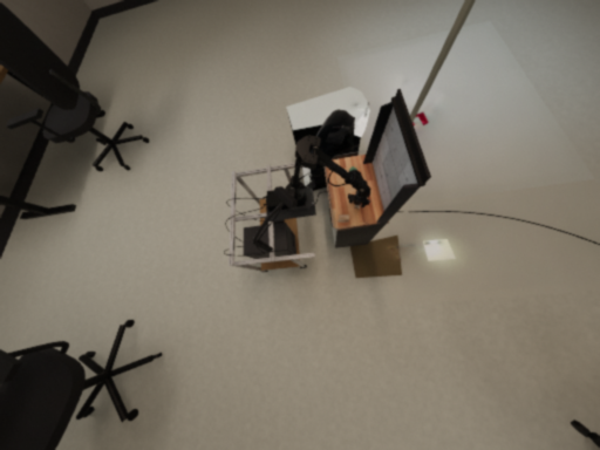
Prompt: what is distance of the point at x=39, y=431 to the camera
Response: 90.6 cm

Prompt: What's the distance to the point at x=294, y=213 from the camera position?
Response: 93.1 cm

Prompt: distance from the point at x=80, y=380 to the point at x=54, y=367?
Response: 15.9 cm

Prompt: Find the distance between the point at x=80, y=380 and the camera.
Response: 98.1 cm

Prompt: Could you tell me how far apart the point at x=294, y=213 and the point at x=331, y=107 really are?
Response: 79.1 cm

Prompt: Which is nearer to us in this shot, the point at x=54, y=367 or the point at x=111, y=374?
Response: The point at x=54, y=367

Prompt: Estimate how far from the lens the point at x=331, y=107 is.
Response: 120.7 cm

